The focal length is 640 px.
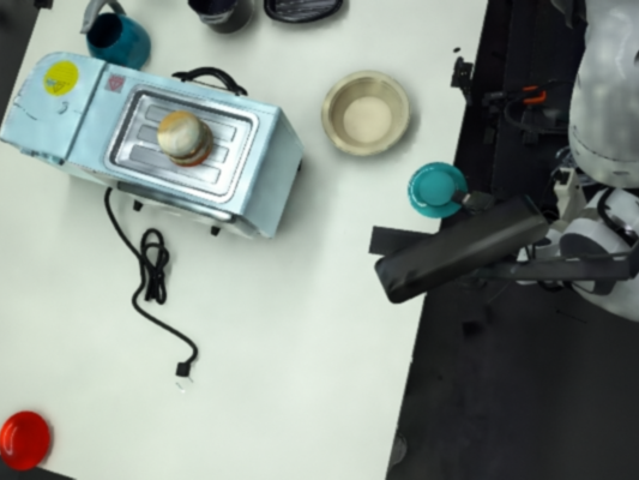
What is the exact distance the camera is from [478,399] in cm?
175.4

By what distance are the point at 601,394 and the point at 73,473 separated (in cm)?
131.3

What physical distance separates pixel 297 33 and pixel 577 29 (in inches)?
20.25

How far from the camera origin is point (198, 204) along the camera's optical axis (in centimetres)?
100.2

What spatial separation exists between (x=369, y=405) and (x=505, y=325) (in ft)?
2.769

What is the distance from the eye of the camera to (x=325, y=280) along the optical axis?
1116 mm

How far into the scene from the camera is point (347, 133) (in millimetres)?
1162

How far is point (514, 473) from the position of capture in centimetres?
169.8

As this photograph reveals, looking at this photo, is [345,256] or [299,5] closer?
[345,256]

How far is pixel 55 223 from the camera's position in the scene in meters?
1.242

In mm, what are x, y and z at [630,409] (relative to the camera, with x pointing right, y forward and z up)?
(820, 1675, -448)

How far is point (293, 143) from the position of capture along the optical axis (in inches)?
42.32

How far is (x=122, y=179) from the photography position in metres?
1.013

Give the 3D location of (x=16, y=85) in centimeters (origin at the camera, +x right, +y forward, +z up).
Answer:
(-62.5, 132.6, 31.8)

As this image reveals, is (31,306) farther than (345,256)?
Yes

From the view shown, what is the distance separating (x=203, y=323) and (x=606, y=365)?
1.146m

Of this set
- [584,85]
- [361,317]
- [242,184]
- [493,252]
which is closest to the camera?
[584,85]
